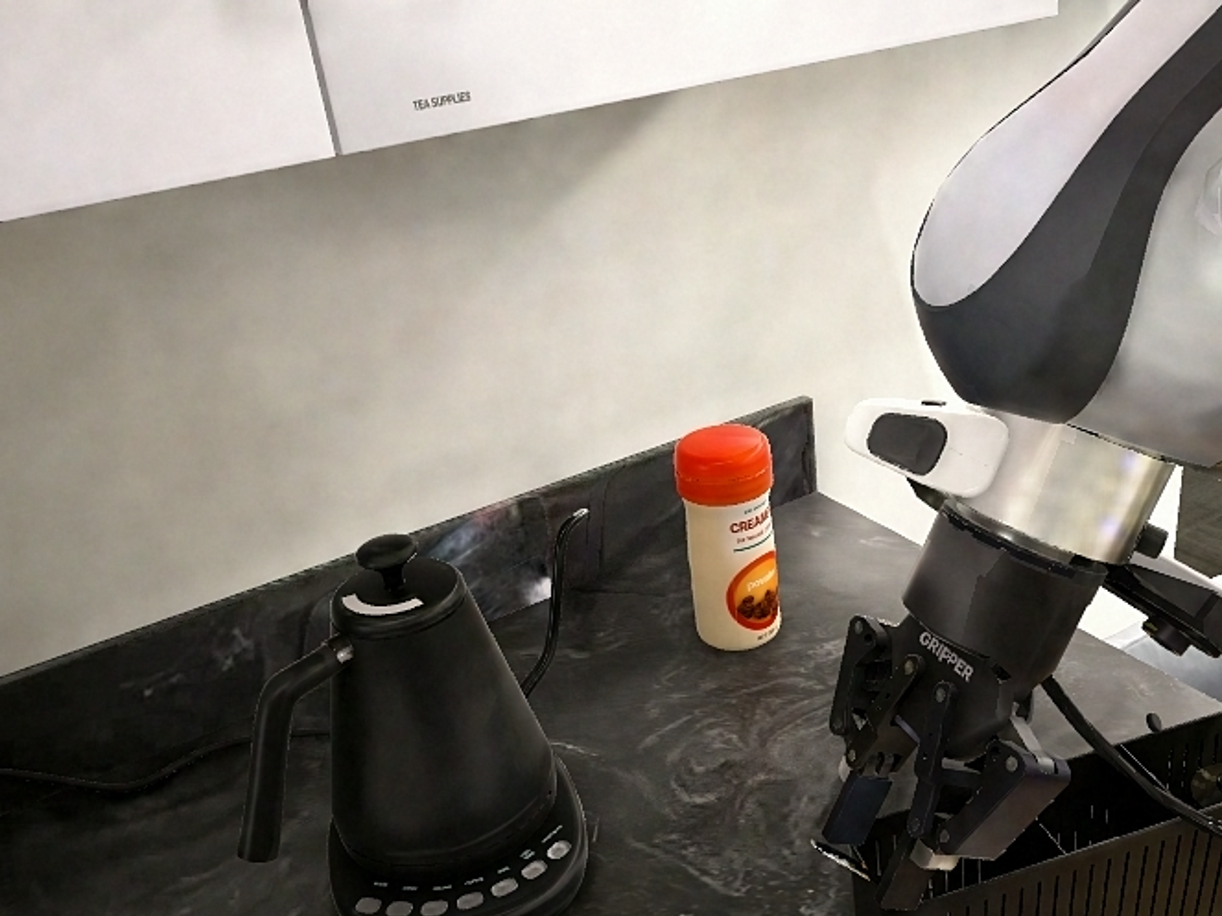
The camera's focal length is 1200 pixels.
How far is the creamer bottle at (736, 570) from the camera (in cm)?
95.7
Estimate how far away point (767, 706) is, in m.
0.90
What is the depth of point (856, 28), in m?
0.68
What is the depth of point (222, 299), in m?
0.84
